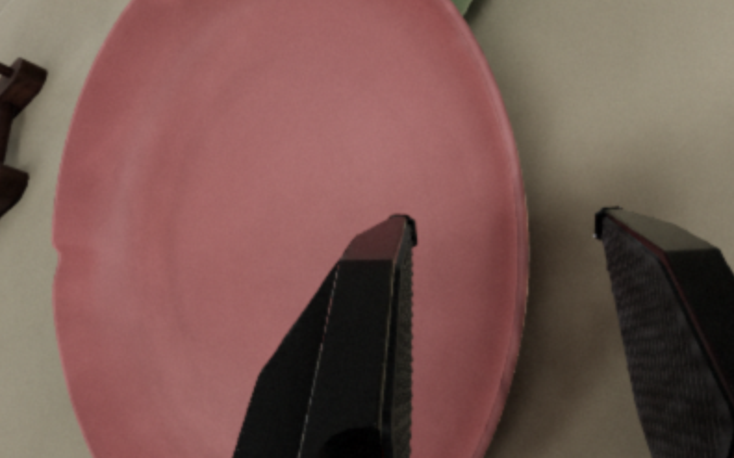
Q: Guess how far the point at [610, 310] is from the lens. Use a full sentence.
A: The distance between the lens and the point at [610, 310] is 16.2cm.
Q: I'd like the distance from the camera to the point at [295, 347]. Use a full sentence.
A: The picture puts the point at [295, 347] at a depth of 7.8cm.
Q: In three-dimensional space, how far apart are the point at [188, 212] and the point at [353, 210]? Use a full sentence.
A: The vector from the point at [188, 212] to the point at [353, 210] has a length of 7.8cm.
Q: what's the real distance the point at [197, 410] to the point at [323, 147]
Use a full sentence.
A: Taking depth into account, the point at [197, 410] and the point at [323, 147] are 10.4cm apart.
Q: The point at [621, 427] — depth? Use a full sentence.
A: The distance from the camera to the point at [621, 427] is 15.1cm.
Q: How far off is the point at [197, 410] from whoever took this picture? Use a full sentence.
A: The distance from the camera to the point at [197, 410] comes out to 24.1cm.
